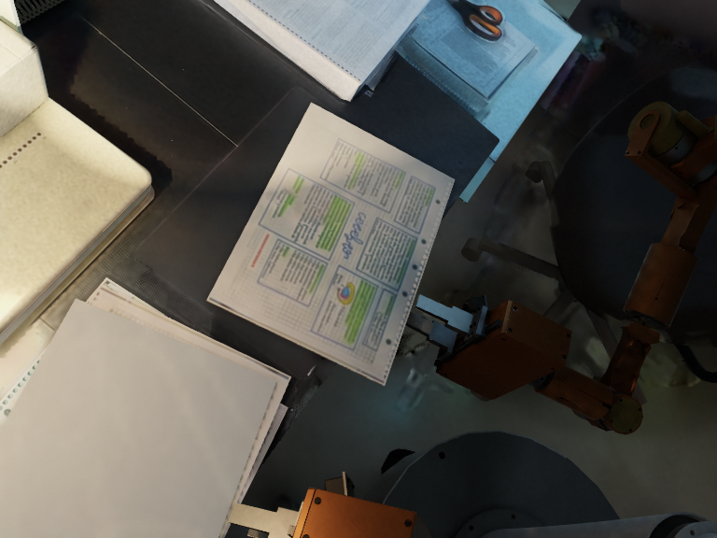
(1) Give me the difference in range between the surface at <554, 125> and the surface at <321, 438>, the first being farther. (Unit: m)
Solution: approximately 0.67 m
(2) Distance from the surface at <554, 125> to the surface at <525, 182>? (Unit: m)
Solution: approximately 0.28 m
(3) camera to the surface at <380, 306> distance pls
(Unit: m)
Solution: approximately 0.77 m
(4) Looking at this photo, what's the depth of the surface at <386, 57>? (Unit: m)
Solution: approximately 0.91 m
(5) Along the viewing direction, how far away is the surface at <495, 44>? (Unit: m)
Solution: approximately 1.22 m
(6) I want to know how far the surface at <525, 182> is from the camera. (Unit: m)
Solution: approximately 2.01 m
